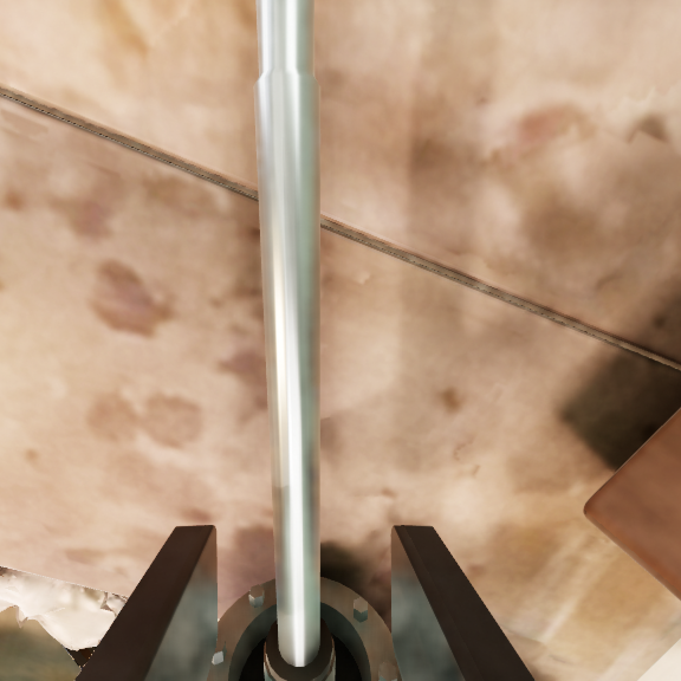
Which is in closer range of the fingertips, point [564, 300] or point [324, 425]?
Point [324, 425].
By how much should the gripper move forward to bring its tips level with point [202, 420]?
About 1.8 cm.
Which way and how far, horizontally and vertically, to line the fingers up with point [202, 420]?
Left by 2.3 cm / up by 2.3 cm.
